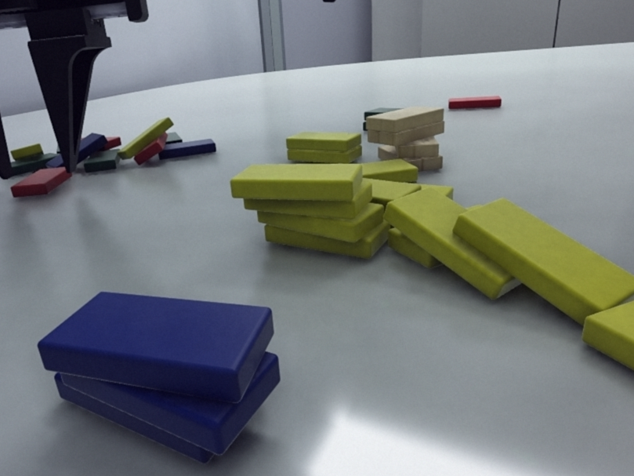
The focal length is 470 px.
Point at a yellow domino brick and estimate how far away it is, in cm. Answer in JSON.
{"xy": [407, 214], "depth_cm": 14.4}
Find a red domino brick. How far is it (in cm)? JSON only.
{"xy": [34, 182], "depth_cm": 28.0}
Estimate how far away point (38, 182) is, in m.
0.279
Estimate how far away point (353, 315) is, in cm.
12.8
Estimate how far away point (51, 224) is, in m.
0.228
